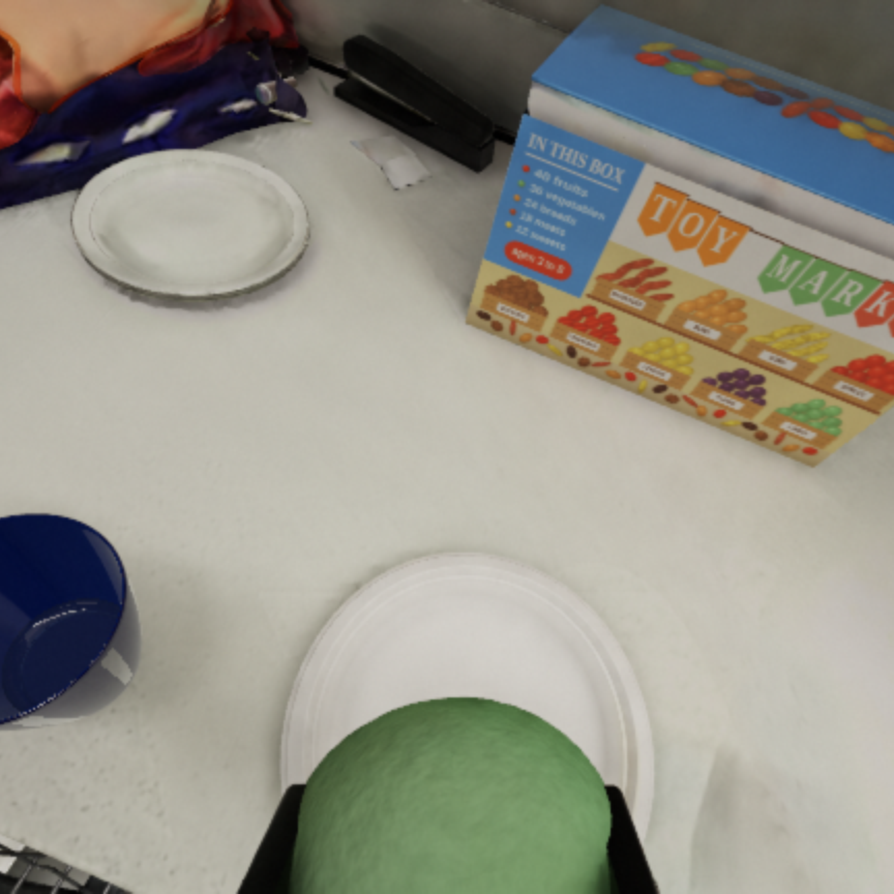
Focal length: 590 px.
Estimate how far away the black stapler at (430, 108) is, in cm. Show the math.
Physical size ≈ 15.8 cm
Edge pixels: (343, 62), (494, 143)
Apparent size = sqrt((494 - 343)^2 + (143 - 62)^2) = 171 px
Depth = focal length * physical size / apparent size = 590 * 15.8 / 171 = 54.5 cm
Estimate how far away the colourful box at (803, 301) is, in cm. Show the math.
Physical size ≈ 23.5 cm
Edge pixels: (780, 454), (835, 91)
Apparent size = sqrt((835 - 780)^2 + (454 - 91)^2) = 367 px
Depth = focal length * physical size / apparent size = 590 * 23.5 / 367 = 37.8 cm
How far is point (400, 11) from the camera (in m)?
0.542
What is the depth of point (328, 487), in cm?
34.9
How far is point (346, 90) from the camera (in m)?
0.566
